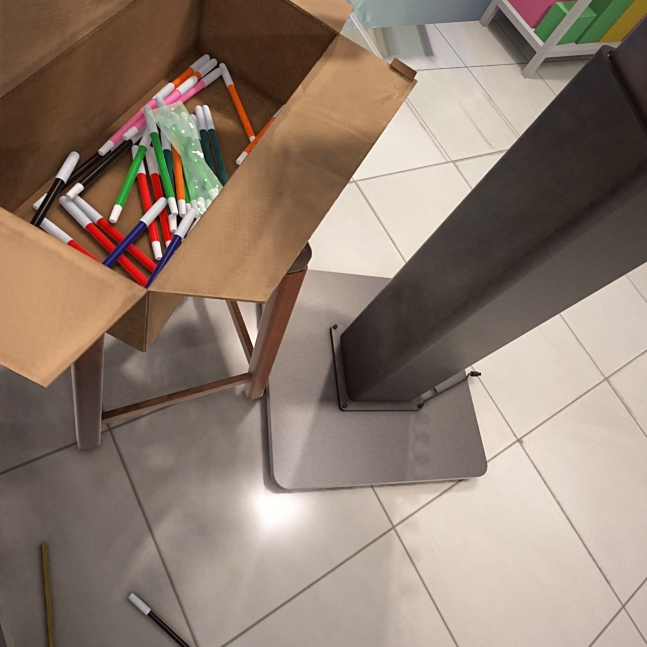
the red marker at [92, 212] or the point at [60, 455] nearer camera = red marker at [92, 212]
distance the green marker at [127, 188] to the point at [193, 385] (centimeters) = 52.2
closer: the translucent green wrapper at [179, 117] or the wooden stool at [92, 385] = translucent green wrapper
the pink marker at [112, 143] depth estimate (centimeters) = 50.7
